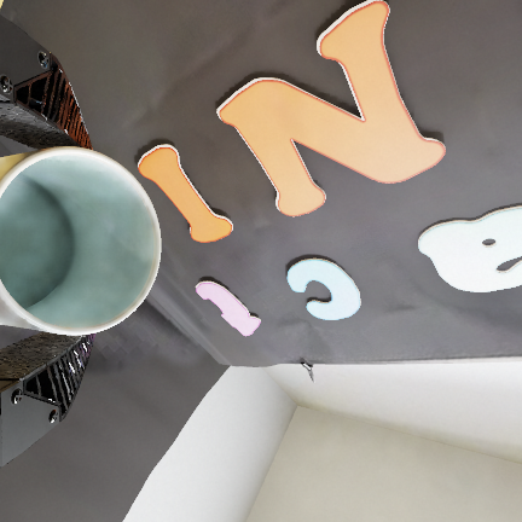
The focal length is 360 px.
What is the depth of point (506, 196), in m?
0.64
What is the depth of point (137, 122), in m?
0.89
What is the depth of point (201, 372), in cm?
168.2
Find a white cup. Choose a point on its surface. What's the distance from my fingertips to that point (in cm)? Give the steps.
Where the fingertips would meet: pixel (96, 241), depth ~ 19.5 cm
White cup: pixel (61, 255), depth ~ 22.7 cm
Ahead = object depth - fingertip depth = 22.7 - 19.5 = 3.2 cm
Right of the fingertips ~ -3.5 cm
Down from the fingertips ~ 0.7 cm
Total distance = sqrt(ahead**2 + right**2 + down**2) = sqrt(3.2**2 + (-3.5)**2 + 0.7**2) = 4.8 cm
